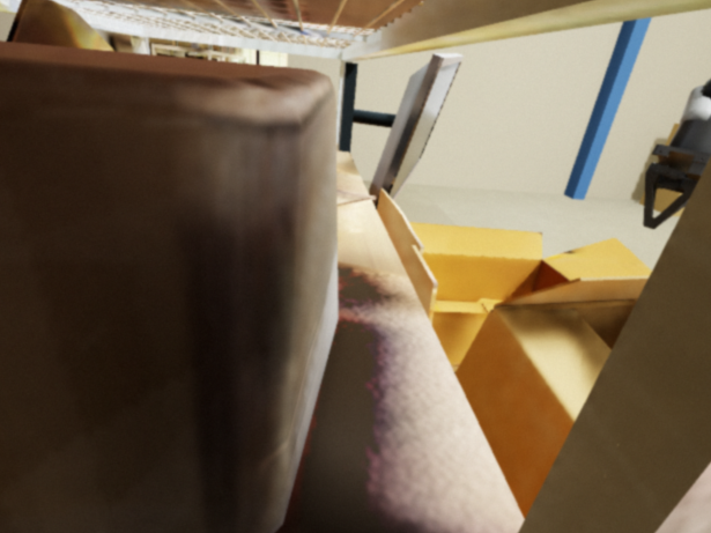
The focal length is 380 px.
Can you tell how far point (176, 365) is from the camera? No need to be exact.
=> The depth is 0.09 m.
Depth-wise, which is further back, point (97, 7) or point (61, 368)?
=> point (97, 7)
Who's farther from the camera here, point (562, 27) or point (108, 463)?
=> That's point (562, 27).
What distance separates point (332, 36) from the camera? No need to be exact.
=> I'd say 0.47 m.
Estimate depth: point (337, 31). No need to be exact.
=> Its depth is about 0.46 m.
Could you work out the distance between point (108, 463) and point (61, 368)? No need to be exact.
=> My estimate is 0.03 m.
